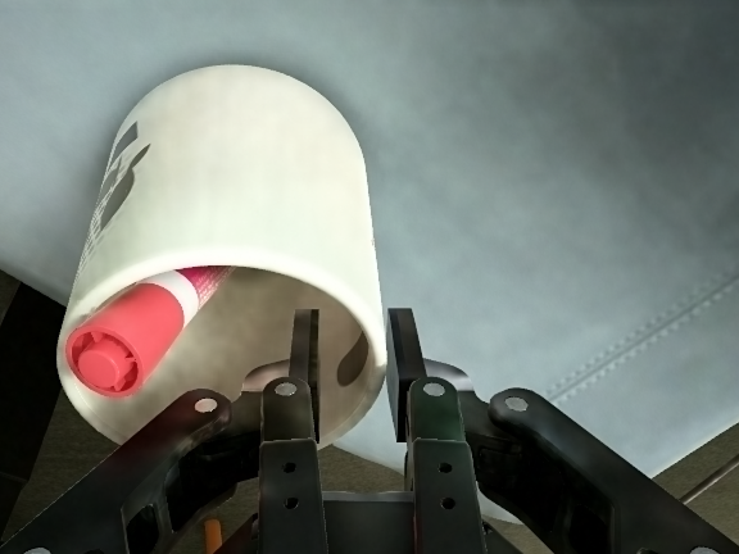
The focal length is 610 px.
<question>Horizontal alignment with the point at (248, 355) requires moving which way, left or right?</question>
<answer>Easy: left.</answer>
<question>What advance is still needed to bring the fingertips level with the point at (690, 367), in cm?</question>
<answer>It's 7 cm.</answer>
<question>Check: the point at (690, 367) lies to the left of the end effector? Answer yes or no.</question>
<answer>no</answer>
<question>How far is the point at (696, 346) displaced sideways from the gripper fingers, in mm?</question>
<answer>162 mm to the right to line up with the point at (696, 346).</answer>
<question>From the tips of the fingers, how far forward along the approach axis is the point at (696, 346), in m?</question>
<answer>I'd say 0.07 m.</answer>
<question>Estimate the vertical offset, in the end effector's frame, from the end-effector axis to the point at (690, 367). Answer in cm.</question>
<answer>For the arm to point straight at the point at (690, 367), its up/down shift in the tool frame is 6 cm down.</answer>
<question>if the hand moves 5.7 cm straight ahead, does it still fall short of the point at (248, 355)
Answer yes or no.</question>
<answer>no</answer>
